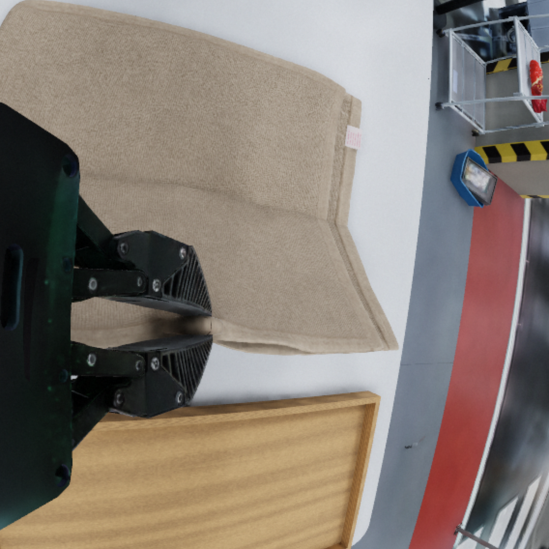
Camera-to-point (370, 330) range? No need to be exact.
About 32 cm.

How much distance separates the camera from the wooden tray wall near (265, 409)? No need to be exact.
About 36 cm.

Which is closer: point (55, 395), the rack near (468, 101)?
Point (55, 395).

Based on this photo, what's the distance between the rack near (468, 101) and the wooden tray wall near (265, 409)? No need to be exact.
About 185 cm.

Guess how far point (414, 296) is from the lens. No need to be exact.
About 170 cm.

For point (234, 447) and point (77, 95), how much farther from the camera is the first? No need to be exact.
About 9 cm.

Estimate how far from the lens point (312, 211) is. No need to be exact.
About 40 cm.

depth from camera for point (384, 55)
No need to be exact.
About 45 cm.

